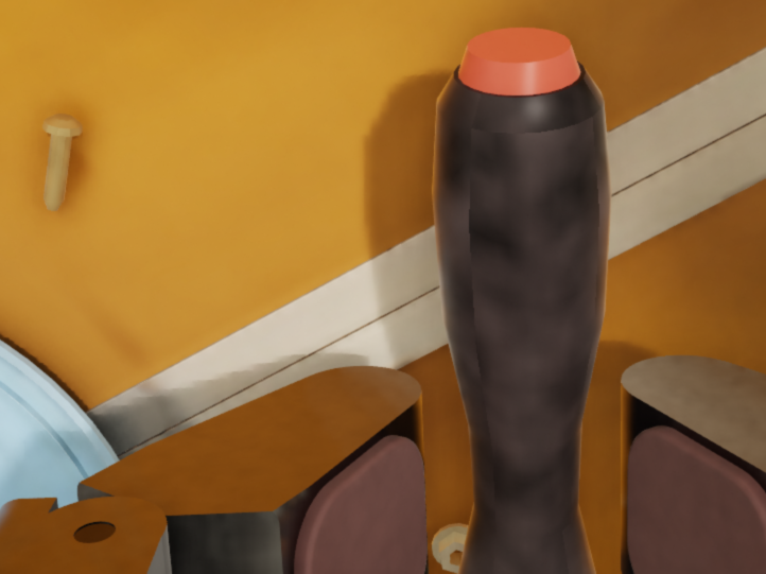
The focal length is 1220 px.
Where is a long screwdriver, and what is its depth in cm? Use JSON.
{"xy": [533, 174], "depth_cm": 15.9}
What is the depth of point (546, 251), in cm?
16.4
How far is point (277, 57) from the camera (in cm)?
21.4
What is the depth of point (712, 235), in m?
0.23
